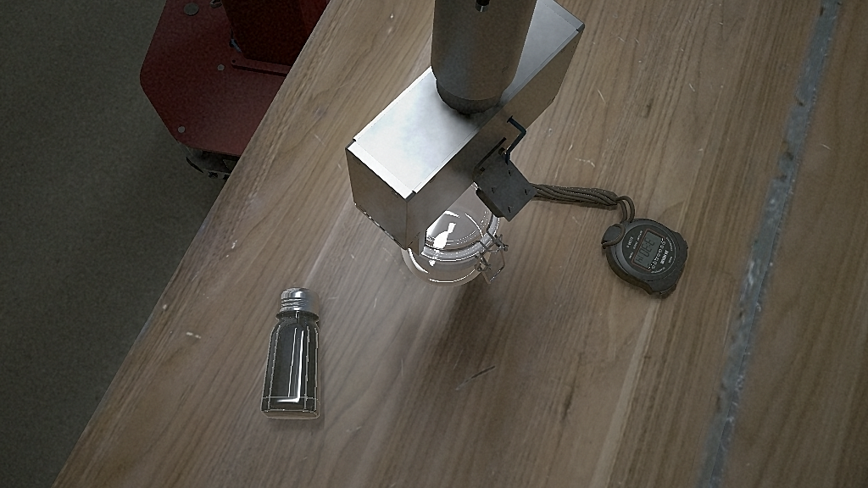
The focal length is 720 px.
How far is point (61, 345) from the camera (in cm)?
147.5
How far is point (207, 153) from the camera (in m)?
1.373
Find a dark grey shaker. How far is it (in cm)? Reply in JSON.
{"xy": [291, 366], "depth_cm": 55.4}
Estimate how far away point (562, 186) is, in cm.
65.3
